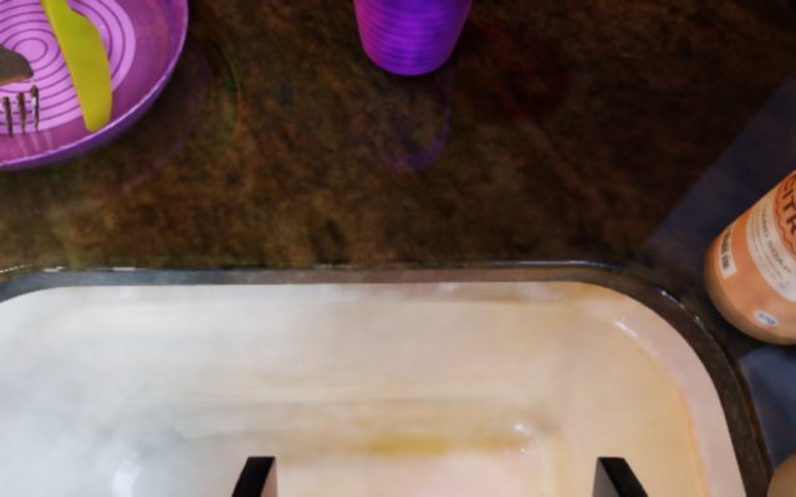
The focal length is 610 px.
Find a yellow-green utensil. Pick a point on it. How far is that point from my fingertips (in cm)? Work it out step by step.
Where the fingertips would meet: at (431, 458), depth ≈ 17.6 cm
Yellow-green utensil: at (82, 42), depth ≈ 33.9 cm
Forward = object depth - fingertip depth = 33.9 - 17.6 = 16.3 cm
Right of the fingertips ≈ -18.7 cm
Down from the fingertips ≈ -17.7 cm
Total distance = sqrt(forward^2 + right^2 + down^2) = sqrt(16.3^2 + (-18.7)^2 + (-17.7)^2) = 30.5 cm
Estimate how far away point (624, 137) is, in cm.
35.6
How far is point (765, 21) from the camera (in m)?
0.407
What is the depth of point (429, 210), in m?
0.324
